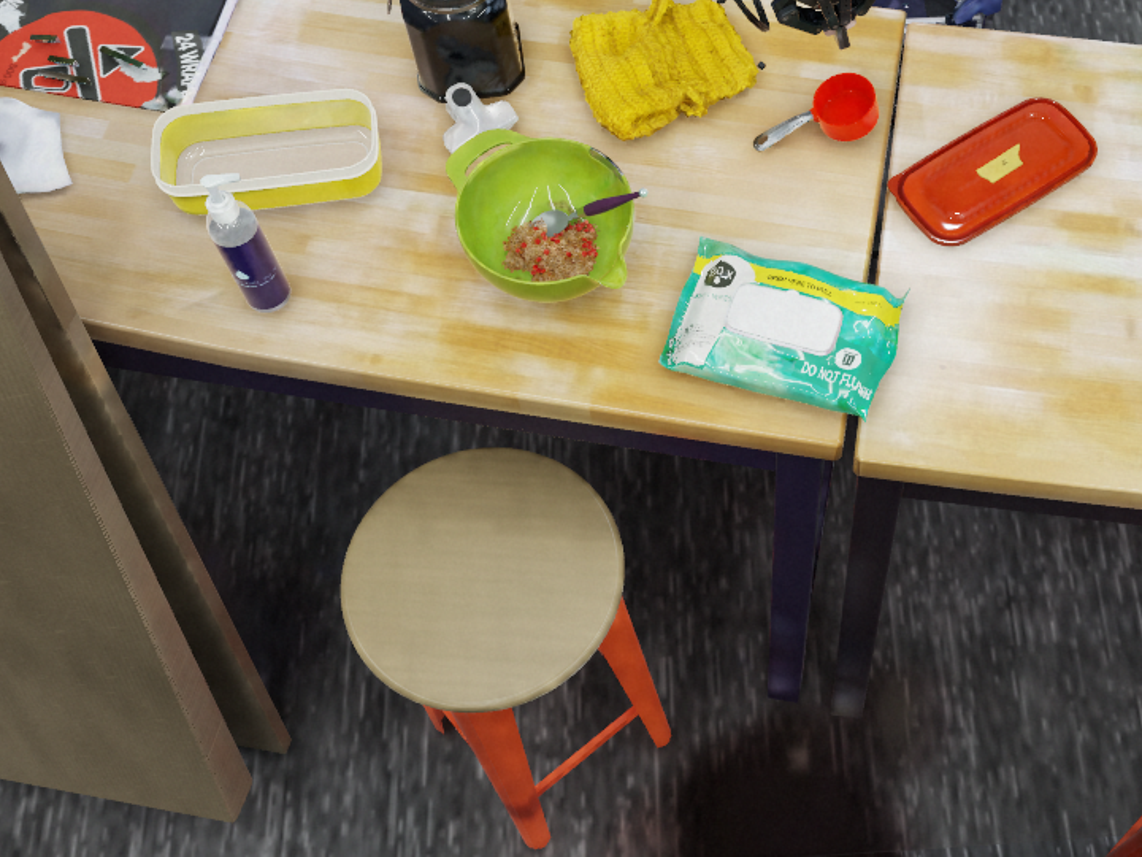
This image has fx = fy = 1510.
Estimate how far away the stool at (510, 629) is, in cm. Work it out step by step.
Real span ≈ 29.9 cm
Opposite edges: (421, 704), (620, 539)
Span in the image = sqrt((620 - 421)^2 + (704 - 539)^2) = 259 px
Distance from the camera = focal length * real span / span in the image = 1510 * 29.9 / 259 = 174.3 cm
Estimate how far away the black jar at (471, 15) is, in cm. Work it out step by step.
Real span ≈ 11.6 cm
Opposite edges: (406, 29), (510, 7)
Span in the image = sqrt((510 - 406)^2 + (29 - 7)^2) = 106 px
Distance from the camera = focal length * real span / span in the image = 1510 * 11.6 / 106 = 165.2 cm
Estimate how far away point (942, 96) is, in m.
1.783
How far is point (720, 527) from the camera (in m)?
2.572
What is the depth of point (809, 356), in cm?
156.5
